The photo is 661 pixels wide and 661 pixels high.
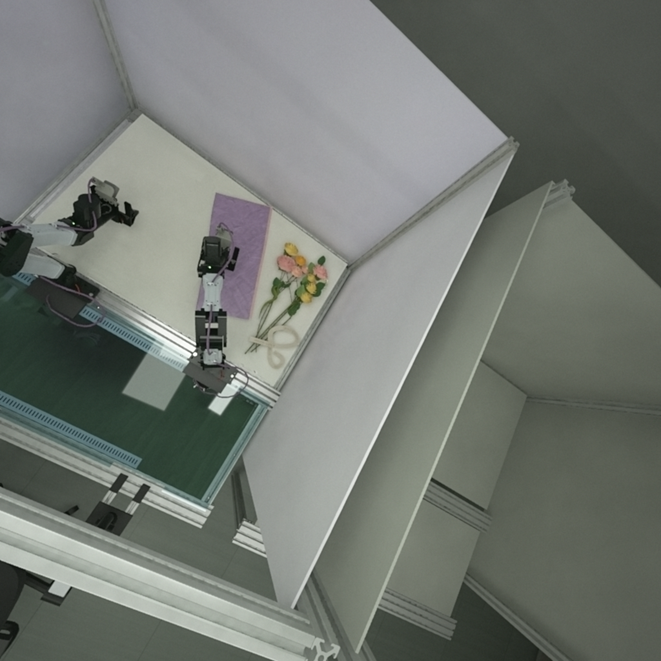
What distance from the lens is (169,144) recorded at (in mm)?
1373

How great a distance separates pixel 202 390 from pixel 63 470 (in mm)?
1171

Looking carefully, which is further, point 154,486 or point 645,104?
point 645,104

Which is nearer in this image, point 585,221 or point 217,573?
point 585,221

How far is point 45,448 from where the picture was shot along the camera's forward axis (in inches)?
43.93

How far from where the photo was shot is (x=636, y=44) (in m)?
1.262

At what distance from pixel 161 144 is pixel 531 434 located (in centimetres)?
239.9

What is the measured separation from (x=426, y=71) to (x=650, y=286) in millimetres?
852

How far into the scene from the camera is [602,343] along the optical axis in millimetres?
1191

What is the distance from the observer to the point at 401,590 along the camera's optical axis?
149.2 cm

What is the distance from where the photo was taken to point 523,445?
179.7cm

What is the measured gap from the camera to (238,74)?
0.972 meters

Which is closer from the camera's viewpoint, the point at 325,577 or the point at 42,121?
the point at 325,577

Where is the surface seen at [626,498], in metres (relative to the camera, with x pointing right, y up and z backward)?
(1.223, -0.695, -1.292)

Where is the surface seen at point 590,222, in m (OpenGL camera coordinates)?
(0.679, 0.282, -0.815)

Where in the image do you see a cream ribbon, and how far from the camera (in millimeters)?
[275,353], 1420 millimeters

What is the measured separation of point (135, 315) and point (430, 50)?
194.3 centimetres

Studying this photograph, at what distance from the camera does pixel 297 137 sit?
1.073 metres
